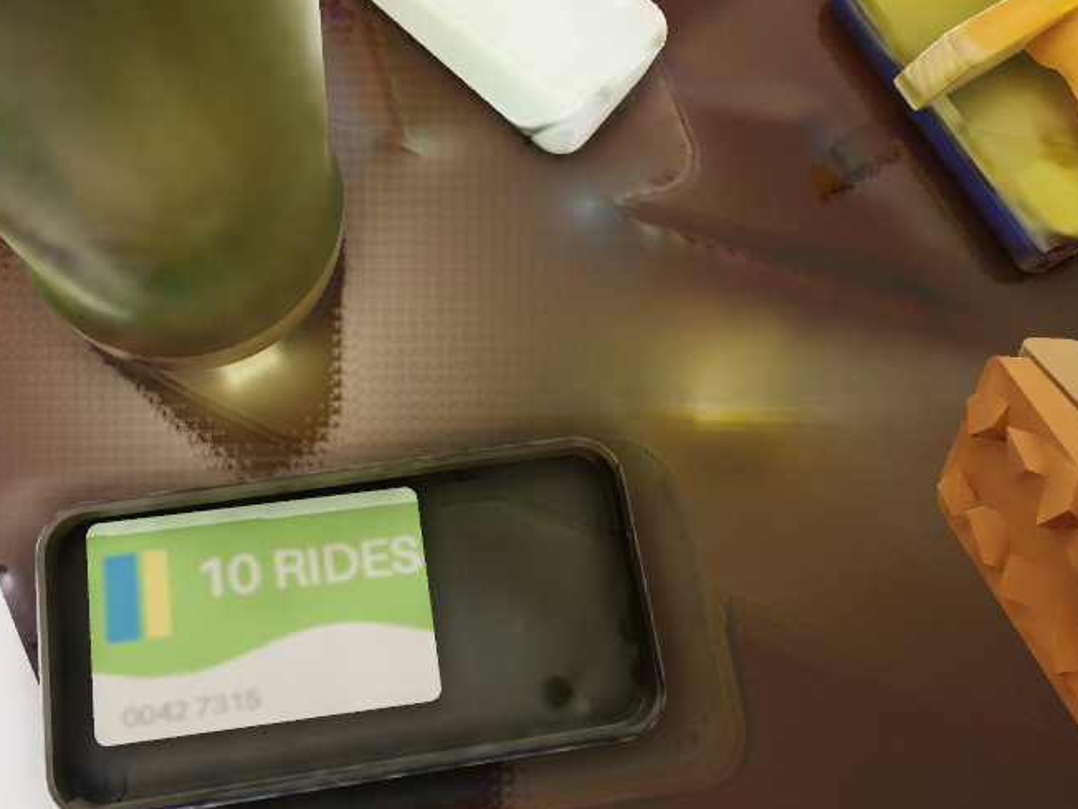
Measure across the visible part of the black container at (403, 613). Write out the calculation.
True size ≈ 15.0 cm
Opposite edges: (39, 671), (644, 575)
Size in pixels = √((644 - 39)² + (671 - 575)²) = 613 px
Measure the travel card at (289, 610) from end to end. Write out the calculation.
True size ≈ 8.3 cm
Opposite edges: (91, 636), (429, 593)
Size in pixels = √((429 - 91)² + (636 - 593)²) = 341 px
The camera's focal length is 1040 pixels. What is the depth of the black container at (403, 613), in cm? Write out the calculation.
Distance from the camera = focal length × true size / size in pixels = 1040 × 15.0 / 613 = 25.4 cm
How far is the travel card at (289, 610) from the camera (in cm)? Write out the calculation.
Distance from the camera = focal length × true size / size in pixels = 1040 × 8.3 / 341 = 25.3 cm
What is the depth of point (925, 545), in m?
0.28
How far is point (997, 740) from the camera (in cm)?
26.1
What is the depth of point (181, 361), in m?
0.26
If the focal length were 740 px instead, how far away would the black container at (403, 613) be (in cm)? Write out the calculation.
Distance from the camera = focal length × true size / size in pixels = 740 × 15.0 / 613 = 18.1 cm
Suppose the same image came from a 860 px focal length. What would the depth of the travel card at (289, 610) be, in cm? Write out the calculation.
Distance from the camera = focal length × true size / size in pixels = 860 × 8.3 / 341 = 20.9 cm
